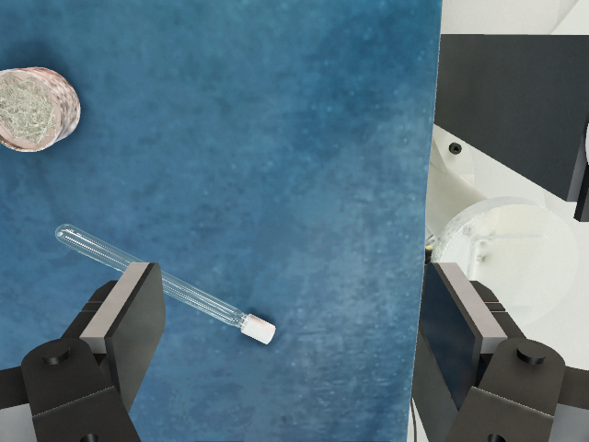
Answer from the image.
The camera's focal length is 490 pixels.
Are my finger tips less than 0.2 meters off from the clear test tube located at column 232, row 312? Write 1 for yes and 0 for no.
0
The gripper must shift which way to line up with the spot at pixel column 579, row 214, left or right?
right
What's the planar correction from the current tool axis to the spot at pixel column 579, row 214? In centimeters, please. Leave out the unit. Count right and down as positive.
25.4, 8.8
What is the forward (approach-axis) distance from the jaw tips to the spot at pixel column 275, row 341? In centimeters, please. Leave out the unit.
27.8
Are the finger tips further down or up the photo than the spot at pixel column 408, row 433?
up
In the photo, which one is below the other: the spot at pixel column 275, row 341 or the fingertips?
the spot at pixel column 275, row 341
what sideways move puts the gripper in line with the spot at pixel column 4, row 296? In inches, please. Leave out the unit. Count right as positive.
-10.6
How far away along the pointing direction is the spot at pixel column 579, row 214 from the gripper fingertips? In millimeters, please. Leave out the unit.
283
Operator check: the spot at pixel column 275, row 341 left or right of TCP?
left
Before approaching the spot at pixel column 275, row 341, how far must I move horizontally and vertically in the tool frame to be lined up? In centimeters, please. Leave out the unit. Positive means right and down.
-1.8, 22.0
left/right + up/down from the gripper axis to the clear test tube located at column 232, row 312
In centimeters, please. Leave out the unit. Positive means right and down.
-5.7, 17.7
